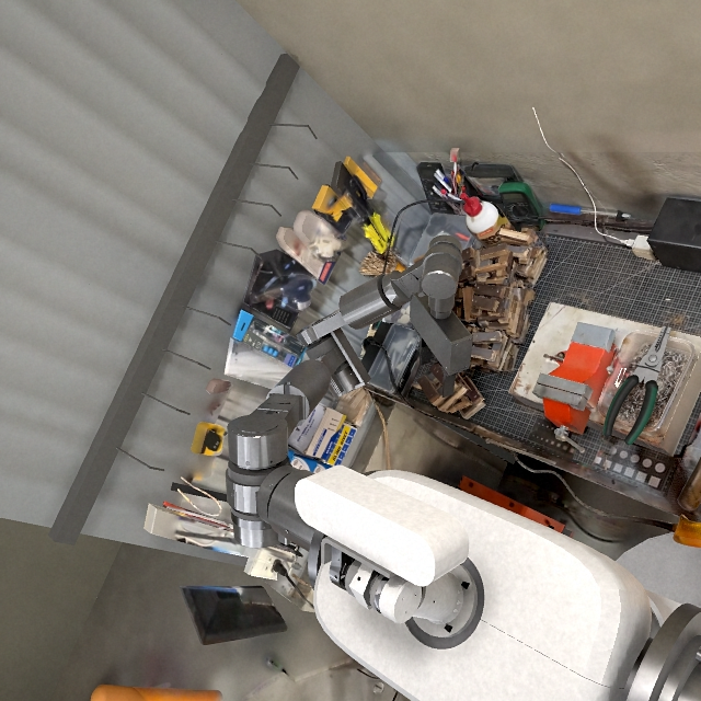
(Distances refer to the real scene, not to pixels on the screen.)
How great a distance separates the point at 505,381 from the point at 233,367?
55.1cm

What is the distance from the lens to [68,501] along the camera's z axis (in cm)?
127.0

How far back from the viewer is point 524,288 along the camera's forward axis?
1.473 meters

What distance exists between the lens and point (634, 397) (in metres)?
1.184

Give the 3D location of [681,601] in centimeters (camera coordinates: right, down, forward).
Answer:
(71.4, 54.2, 151.1)

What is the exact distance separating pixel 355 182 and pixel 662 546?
1.055 metres

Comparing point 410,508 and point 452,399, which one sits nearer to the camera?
point 410,508

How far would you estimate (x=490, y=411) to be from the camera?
1.436m

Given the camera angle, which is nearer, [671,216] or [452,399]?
[671,216]

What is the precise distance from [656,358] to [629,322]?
0.114 meters

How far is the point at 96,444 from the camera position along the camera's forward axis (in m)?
1.282

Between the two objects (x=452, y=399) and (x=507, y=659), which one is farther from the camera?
(x=452, y=399)

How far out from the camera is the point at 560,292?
1439 millimetres

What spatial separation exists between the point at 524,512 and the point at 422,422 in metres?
0.334

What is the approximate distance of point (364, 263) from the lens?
5.580 feet

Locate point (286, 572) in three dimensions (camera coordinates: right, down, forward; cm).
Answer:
(-14.6, 50.4, 159.4)

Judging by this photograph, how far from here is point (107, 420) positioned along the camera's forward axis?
1289 millimetres
